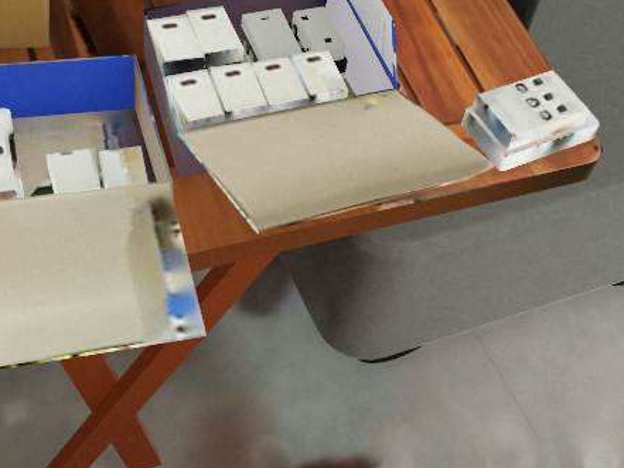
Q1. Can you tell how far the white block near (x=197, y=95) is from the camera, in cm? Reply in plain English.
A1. The z-distance from the camera to the white block near (x=197, y=95) is 55 centimetres.

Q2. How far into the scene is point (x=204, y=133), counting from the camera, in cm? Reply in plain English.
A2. Point (x=204, y=133) sits 53 centimetres from the camera.

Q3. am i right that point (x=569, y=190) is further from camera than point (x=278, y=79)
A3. Yes.

